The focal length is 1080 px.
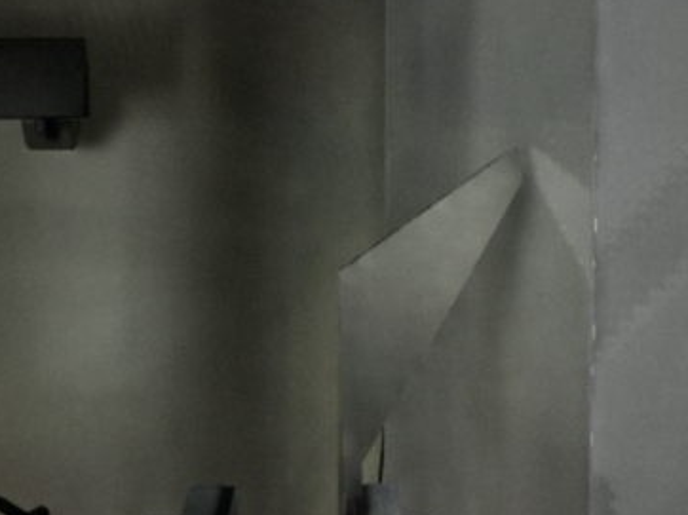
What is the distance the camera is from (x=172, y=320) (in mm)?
991

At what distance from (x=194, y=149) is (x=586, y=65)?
2.873 ft

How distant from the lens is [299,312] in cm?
100.1

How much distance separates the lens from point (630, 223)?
12.2 centimetres

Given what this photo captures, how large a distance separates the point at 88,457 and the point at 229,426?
0.131 m

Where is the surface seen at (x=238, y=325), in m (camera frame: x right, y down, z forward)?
(-0.097, 0.063, 0.997)

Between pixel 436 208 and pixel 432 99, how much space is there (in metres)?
0.081

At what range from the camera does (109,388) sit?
992mm

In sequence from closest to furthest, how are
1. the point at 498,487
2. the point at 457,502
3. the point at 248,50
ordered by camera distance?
the point at 498,487 → the point at 457,502 → the point at 248,50

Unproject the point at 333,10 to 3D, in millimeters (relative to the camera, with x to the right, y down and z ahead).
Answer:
(-10, -225, 981)

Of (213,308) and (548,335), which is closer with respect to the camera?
(548,335)

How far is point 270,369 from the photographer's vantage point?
100.3 cm

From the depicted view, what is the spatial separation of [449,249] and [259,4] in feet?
2.824

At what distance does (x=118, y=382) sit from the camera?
99.2 centimetres

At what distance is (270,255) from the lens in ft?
3.262

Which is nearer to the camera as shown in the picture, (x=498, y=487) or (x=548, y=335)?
(x=548, y=335)

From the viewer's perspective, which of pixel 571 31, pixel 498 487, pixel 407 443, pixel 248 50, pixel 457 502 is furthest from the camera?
pixel 248 50

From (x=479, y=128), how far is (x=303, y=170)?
0.813m

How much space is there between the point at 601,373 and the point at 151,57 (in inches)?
35.13

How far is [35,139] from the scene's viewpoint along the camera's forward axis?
0.918 metres

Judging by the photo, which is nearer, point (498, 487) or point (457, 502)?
point (498, 487)

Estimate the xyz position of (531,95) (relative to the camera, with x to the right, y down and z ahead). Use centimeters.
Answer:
(2.6, -2.2, 14.8)

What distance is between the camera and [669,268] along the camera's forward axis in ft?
0.404
